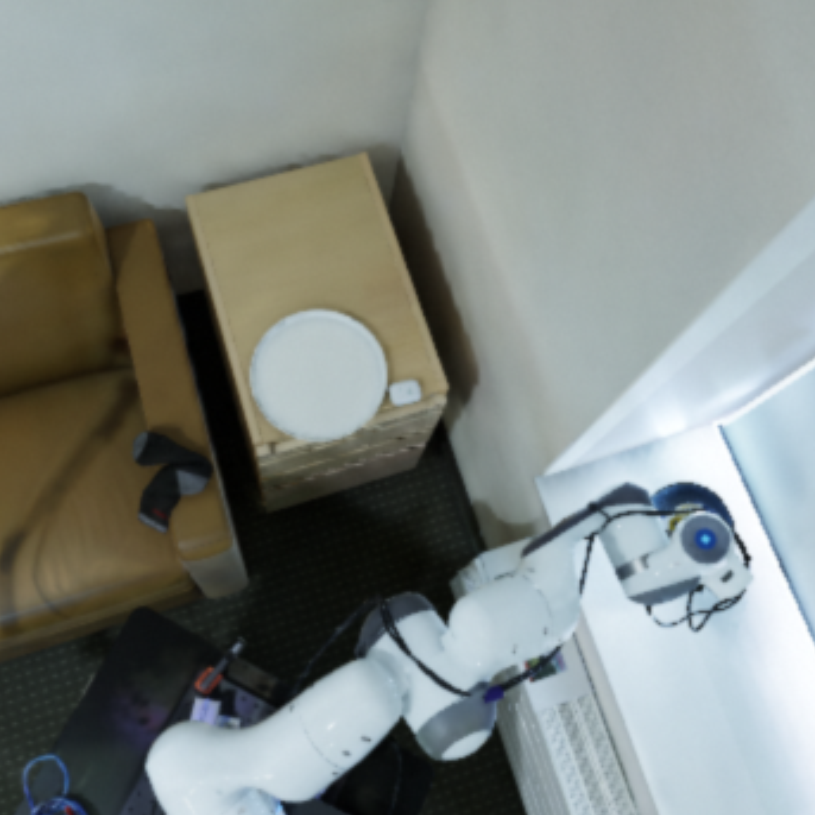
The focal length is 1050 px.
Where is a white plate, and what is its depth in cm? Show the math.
Location: (340, 390)
Edges: (272, 328), (366, 422)
Apparent span = sqrt((366 - 272)^2 + (422 - 328)^2) = 133 px
Actual span: about 26.2 cm
Depth = focal length * actual span / apparent span = 1050 * 26.2 / 133 = 206.8 cm
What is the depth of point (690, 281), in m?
1.19
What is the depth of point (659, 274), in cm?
126.5
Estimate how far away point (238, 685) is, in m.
1.82
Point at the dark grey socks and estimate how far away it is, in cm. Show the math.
Location: (174, 476)
Edges: (140, 520), (180, 444)
Apparent span = sqrt((180 - 140)^2 + (520 - 444)^2) = 86 px
Actual span: about 16.7 cm
Depth = focal length * actual span / apparent span = 1050 * 16.7 / 86 = 203.9 cm
